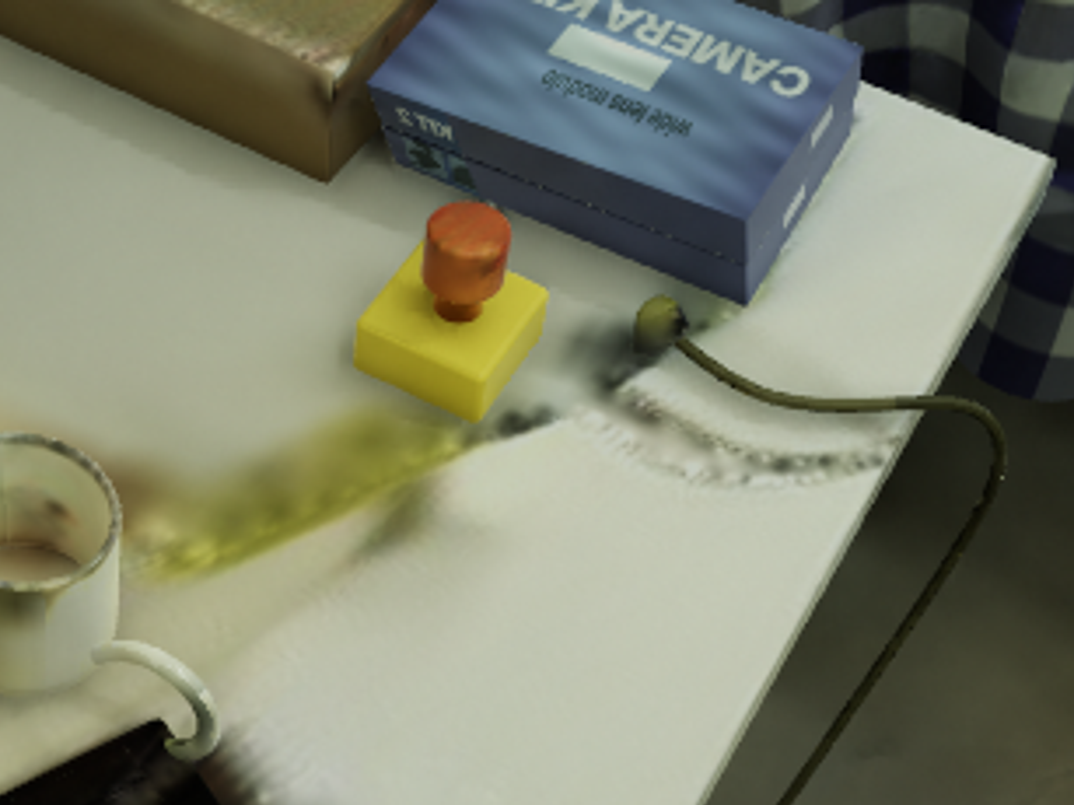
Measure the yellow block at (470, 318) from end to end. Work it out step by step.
Real span ≈ 7.2 cm
Edges: (398, 269), (524, 356)
Span in the image = √((524 − 398)² + (356 − 269)²) = 153 px
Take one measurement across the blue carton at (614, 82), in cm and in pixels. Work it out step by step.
Real span ≈ 20.4 cm
Edges: (430, 10), (814, 160)
Span in the image = √((814 − 430)² + (160 − 10)²) = 412 px
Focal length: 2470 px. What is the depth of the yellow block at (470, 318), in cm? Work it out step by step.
Depth = focal length × real span ÷ span in the image = 2470 × 7.2 ÷ 153 = 116.2 cm
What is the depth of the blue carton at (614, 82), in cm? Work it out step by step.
Depth = focal length × real span ÷ span in the image = 2470 × 20.4 ÷ 412 = 122.3 cm
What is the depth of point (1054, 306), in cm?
166.3
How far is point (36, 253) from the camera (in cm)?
118.7
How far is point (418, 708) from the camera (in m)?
1.049
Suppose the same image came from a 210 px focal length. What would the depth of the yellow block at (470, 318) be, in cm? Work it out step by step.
Depth = focal length × real span ÷ span in the image = 210 × 7.2 ÷ 153 = 9.9 cm
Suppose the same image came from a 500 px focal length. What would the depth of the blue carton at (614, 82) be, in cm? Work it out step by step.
Depth = focal length × real span ÷ span in the image = 500 × 20.4 ÷ 412 = 24.8 cm
